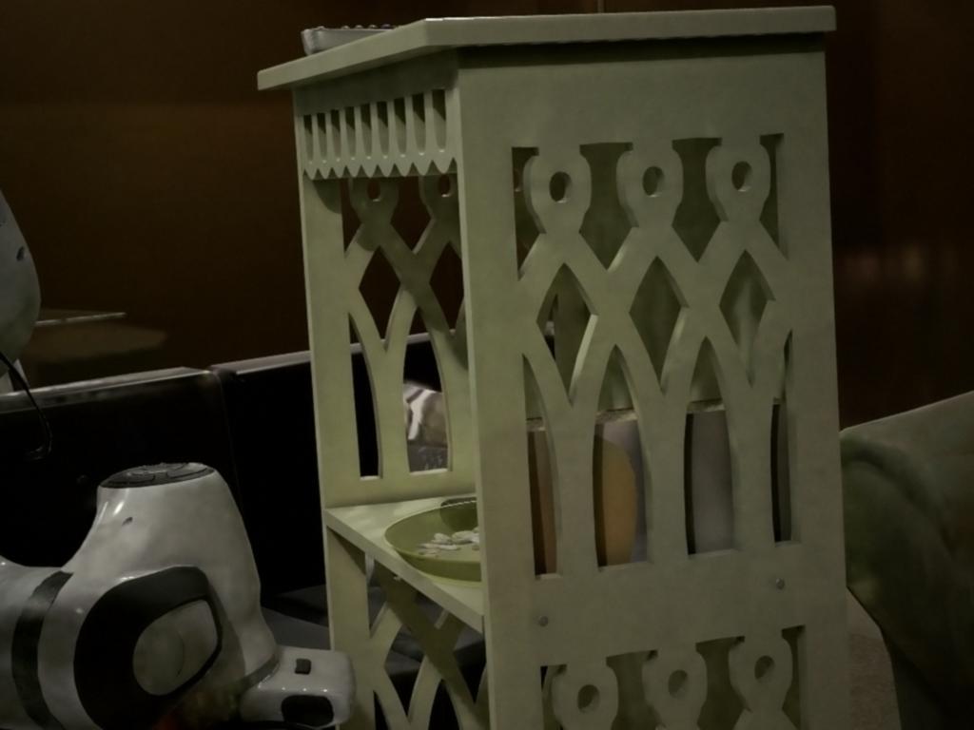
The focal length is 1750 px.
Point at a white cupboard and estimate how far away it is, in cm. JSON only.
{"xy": [711, 164], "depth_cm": 102.6}
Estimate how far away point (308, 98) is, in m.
1.29
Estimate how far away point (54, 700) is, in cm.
96.0
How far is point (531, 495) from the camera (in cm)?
102.0
